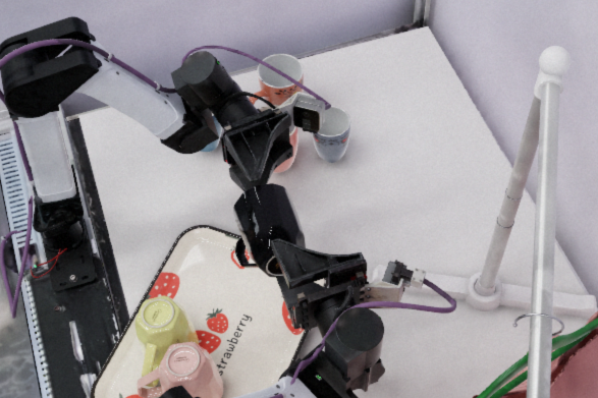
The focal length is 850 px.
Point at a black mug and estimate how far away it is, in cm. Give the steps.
Pixel: (275, 217)
Edges: (267, 184), (271, 276)
Size in the image = sqrt((271 - 267)^2 + (276 - 184)^2) = 92 px
Actual size ≈ 12.9 cm
Distance = focal length * actual size / size in the image = 850 * 12.9 / 92 = 119.2 cm
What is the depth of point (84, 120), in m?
1.556
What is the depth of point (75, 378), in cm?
127.7
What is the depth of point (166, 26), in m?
1.540
